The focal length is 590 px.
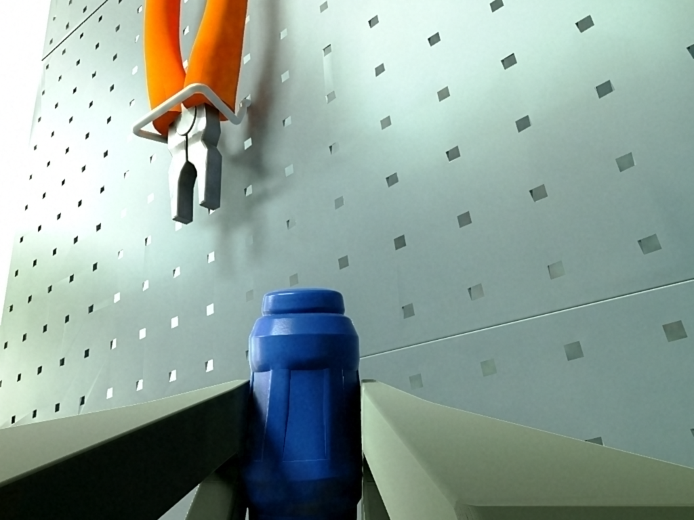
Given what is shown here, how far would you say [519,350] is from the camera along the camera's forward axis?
0.531 ft

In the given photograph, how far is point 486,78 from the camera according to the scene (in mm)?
192

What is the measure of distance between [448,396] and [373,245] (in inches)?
2.32

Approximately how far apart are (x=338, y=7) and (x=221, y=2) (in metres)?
0.051

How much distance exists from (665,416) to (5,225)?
37.19 inches

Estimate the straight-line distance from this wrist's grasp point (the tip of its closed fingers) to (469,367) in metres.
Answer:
0.078

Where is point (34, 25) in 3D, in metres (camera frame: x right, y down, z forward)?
(-0.532, -0.400, 0.998)

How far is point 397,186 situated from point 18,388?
26.7cm

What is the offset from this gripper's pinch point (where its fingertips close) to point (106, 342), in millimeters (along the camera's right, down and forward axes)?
(-113, 14, 189)

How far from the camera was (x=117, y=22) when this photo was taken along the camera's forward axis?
15.23 inches

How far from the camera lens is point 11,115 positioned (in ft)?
3.169

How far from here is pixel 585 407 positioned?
14.8 centimetres

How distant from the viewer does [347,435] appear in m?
0.092

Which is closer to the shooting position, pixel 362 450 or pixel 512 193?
pixel 362 450

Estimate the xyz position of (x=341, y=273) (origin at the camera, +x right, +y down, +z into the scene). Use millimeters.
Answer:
(-2, 5, 209)

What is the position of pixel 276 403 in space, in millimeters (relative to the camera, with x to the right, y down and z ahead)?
(-11, 22, 91)

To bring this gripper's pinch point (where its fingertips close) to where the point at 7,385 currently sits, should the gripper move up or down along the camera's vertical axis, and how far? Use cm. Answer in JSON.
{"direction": "down", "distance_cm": 4.7}

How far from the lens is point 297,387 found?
9.1cm

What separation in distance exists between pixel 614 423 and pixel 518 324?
35 millimetres

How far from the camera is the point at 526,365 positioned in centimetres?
16.0

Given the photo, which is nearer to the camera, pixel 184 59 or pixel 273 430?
pixel 273 430

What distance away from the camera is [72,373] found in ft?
1.004

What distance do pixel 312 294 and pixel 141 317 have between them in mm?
205

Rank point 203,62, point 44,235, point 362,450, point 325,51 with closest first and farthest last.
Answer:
point 362,450, point 203,62, point 44,235, point 325,51

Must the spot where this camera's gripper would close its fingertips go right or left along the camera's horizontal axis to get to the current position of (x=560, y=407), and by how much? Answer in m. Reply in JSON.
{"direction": "right", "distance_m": 0.062}

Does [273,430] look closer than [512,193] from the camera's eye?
Yes

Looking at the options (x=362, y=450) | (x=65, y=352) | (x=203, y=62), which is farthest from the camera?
(x=65, y=352)
